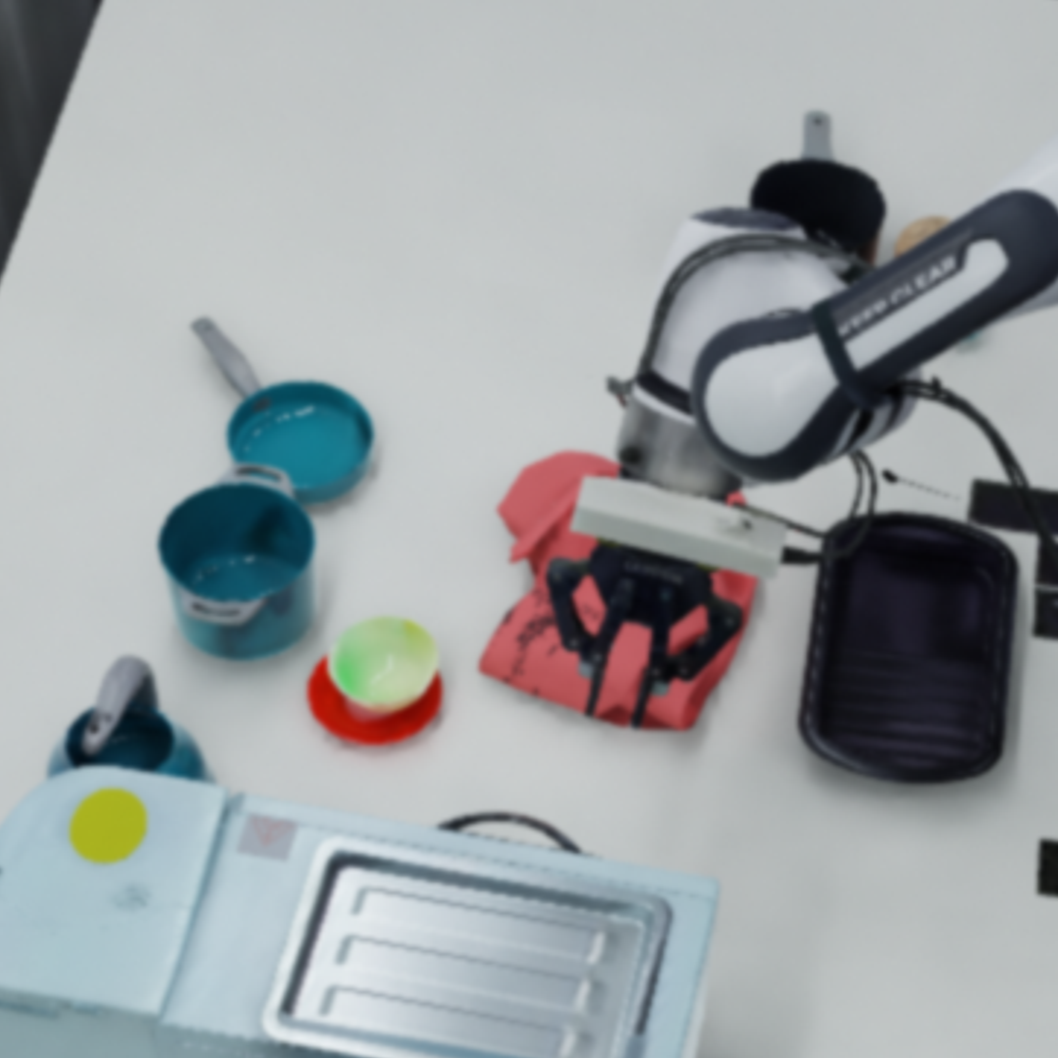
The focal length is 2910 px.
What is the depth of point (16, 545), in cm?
223.1
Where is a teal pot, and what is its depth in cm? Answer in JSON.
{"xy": [238, 600], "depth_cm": 211.6}
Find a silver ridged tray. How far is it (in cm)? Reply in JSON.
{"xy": [527, 933], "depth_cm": 184.1}
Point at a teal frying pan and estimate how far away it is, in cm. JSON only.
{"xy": [311, 436], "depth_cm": 231.9}
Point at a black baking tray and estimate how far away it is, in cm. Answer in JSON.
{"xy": [948, 667], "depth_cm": 224.0}
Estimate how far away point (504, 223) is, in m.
2.479
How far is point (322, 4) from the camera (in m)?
2.618
